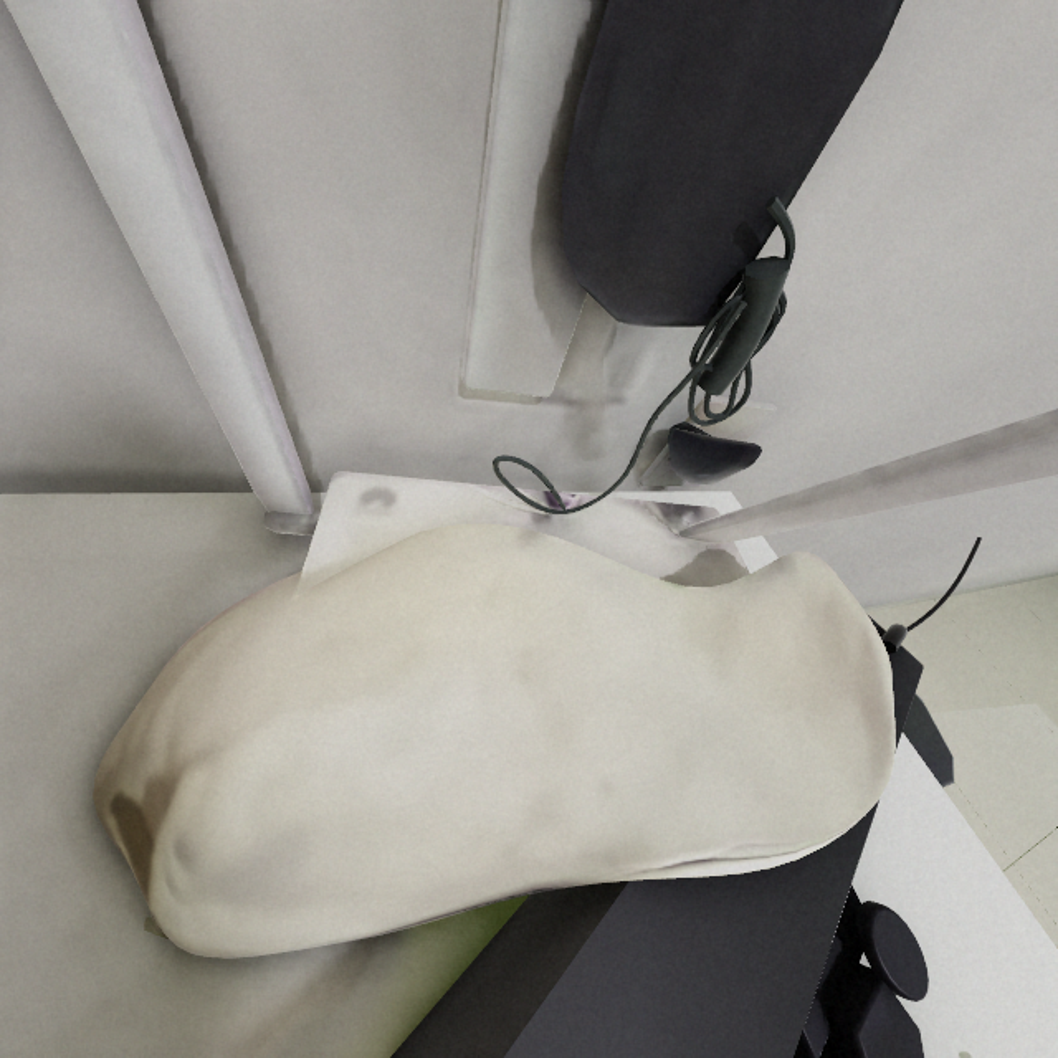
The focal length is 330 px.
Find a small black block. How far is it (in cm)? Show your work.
Position in the image: (724, 460)
Opposite edges: (667, 445), (742, 470)
Size in pixels = √((742 − 667)² + (470 − 445)²) = 79 px
Actual size ≈ 4.1 cm
Distance = focal length × actual size / size in pixels = 330 × 4.1 / 79 = 17.1 cm
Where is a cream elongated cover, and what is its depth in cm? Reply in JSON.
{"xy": [319, 787], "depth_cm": 7.6}
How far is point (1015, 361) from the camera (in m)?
0.211
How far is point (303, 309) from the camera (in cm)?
10.9
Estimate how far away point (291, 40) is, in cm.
7.0
